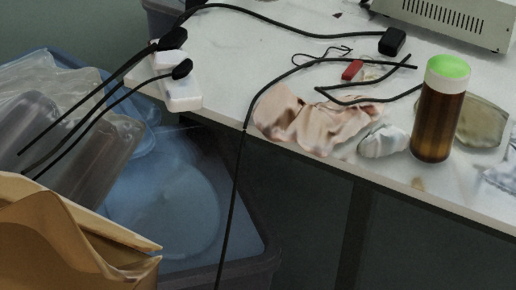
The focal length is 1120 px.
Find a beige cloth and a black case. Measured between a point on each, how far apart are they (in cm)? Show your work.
Beige cloth: pixel (292, 122), depth ≈ 195.8 cm
Black case: pixel (391, 39), depth ≈ 218.4 cm
Gap in the image plane ≈ 26.1 cm
Depth gap = 218.4 - 195.8 = 22.6 cm
Total distance = sqrt(gap in the image plane^2 + depth gap^2) = sqrt(26.1^2 + 22.6^2) = 34.5 cm
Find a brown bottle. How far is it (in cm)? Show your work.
Pixel: (442, 111)
Opposite edges: (414, 119), (456, 129)
Apparent span = sqrt((456 - 414)^2 + (129 - 119)^2) = 43 px
Real span ≈ 7.2 cm
Depth = focal length * real span / apparent span = 1120 * 7.2 / 43 = 187.5 cm
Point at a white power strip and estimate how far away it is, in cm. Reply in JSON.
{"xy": [190, 95], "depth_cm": 197.9}
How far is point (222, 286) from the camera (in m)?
2.437
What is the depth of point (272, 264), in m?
2.431
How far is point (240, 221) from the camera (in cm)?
252.3
